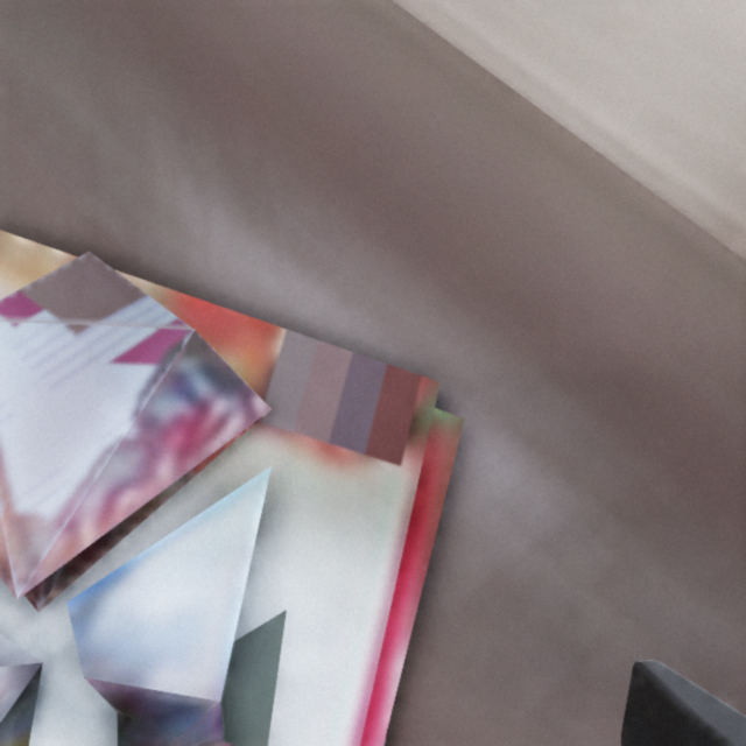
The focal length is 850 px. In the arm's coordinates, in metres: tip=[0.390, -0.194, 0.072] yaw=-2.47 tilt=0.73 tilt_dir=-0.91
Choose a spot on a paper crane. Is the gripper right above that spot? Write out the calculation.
Paper crane: pixel (197, 576)
Going straight down, the gripper lands at: (306, 691)
Gap right in the picture ≈ -0.024 m
Gap up in the picture ≈ 0.025 m
Picture right, in the arm's axes = (cos(yaw), sin(yaw)) = (cos(-2.47), sin(-2.47)) = (-0.783, -0.622)
Picture up, in the arm's axes = (-sin(yaw), cos(yaw)) = (0.622, -0.783)
Move = gap right × picture right + gap up × picture up = -0.024 × (-0.783, -0.622) + 0.025 × (0.622, -0.783) = (0.034, -0.005) m
Target = tip + move = (0.390, -0.194) + (0.034, -0.005) = (0.424, -0.199) m
Length of the move = √(0.034² + (-0.005)²) = 0.034 m
Lined up (within 0.02 m)? 0.034 ≥ 0.02, so no
